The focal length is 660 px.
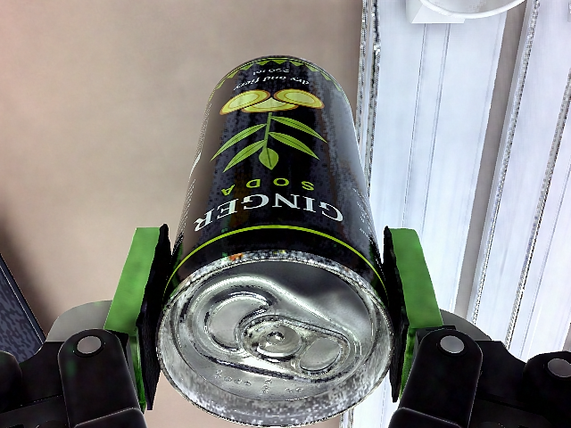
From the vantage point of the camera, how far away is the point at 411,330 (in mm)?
133

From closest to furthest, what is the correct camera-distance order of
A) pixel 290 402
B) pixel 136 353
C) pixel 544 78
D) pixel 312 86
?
pixel 136 353 → pixel 290 402 → pixel 312 86 → pixel 544 78

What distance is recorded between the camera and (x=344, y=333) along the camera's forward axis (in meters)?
0.147

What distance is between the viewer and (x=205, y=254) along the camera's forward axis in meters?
0.138

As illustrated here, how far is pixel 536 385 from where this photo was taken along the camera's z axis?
119 millimetres

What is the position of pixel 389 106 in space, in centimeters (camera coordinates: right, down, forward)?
(5.3, -5.5, 34.0)

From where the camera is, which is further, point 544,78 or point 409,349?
point 544,78

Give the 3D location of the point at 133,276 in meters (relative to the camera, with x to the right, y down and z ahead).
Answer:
(-0.034, 0.014, 0.148)

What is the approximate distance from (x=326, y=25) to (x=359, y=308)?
0.217 metres

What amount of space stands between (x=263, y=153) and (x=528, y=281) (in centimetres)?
28.8

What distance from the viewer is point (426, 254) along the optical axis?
0.390m

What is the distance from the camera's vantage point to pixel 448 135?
34.9cm

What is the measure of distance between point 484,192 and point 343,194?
243 mm

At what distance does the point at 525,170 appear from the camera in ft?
1.181

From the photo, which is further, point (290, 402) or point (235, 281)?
point (290, 402)

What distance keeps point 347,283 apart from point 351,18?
0.715 ft

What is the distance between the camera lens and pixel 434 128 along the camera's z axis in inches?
13.66

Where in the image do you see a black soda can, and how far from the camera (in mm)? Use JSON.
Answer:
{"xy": [246, 229], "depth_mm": 138}
